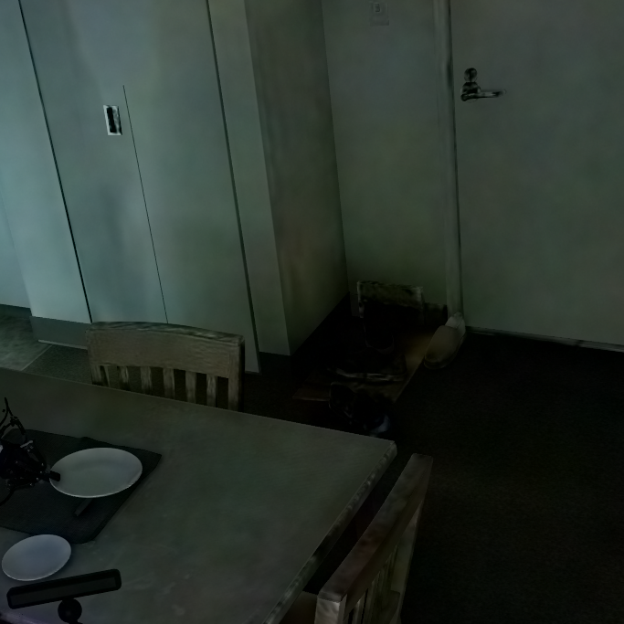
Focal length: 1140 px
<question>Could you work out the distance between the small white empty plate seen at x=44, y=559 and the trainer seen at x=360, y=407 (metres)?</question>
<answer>Around 1.77 meters</answer>
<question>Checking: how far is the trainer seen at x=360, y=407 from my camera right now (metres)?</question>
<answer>Around 3.85 meters</answer>
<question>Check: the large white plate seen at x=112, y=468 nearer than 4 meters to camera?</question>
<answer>Yes</answer>
